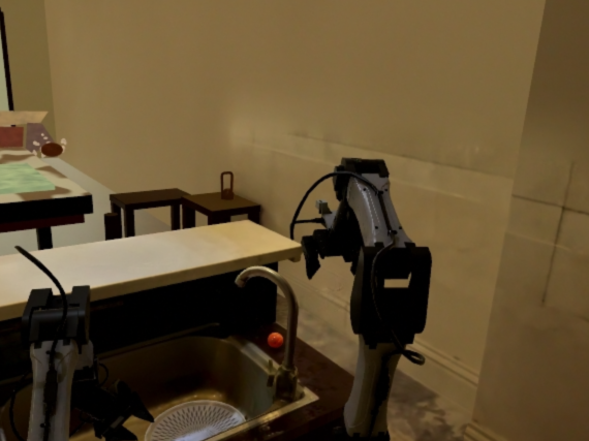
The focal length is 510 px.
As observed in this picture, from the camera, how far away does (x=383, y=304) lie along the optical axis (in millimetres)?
662

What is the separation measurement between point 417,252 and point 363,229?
11.0 cm

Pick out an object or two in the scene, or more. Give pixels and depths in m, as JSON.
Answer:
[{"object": "tap spout", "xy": [288, 375], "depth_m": 1.064}]

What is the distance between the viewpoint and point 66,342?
781mm

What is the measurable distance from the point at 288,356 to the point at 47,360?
0.478 m

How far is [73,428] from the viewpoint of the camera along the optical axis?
1198mm

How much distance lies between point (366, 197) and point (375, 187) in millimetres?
23

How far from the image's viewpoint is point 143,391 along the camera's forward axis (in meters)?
1.291

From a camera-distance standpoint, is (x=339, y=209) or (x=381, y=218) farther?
(x=339, y=209)

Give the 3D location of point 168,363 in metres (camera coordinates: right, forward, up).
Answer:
(-0.327, 1.324, -0.373)

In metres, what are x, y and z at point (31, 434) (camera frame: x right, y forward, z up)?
(-0.358, 0.693, -0.291)

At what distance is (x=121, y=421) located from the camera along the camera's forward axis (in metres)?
1.088

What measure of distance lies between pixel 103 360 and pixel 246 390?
354 mm

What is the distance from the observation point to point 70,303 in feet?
2.737

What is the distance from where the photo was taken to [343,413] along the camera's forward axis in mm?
815

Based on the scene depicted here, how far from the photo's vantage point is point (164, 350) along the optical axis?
4.308ft

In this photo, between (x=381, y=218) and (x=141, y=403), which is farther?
(x=141, y=403)

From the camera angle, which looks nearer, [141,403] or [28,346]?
[28,346]
